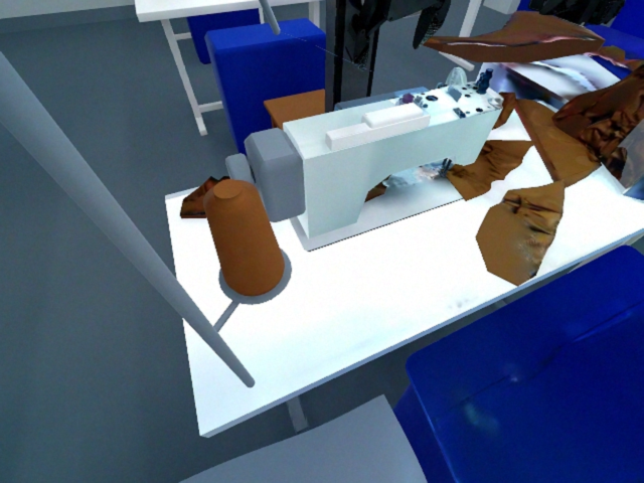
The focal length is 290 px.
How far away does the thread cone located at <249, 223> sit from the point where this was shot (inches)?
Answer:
9.1 inches
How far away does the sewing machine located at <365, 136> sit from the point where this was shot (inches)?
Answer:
18.5 inches
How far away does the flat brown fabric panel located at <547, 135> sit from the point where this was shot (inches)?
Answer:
32.9 inches
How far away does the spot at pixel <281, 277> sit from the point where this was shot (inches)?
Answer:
12.1 inches
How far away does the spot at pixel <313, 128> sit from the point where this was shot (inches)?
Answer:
19.4 inches
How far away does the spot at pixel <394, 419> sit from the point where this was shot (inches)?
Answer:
22.4 inches
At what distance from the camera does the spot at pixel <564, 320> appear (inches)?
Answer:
24.0 inches
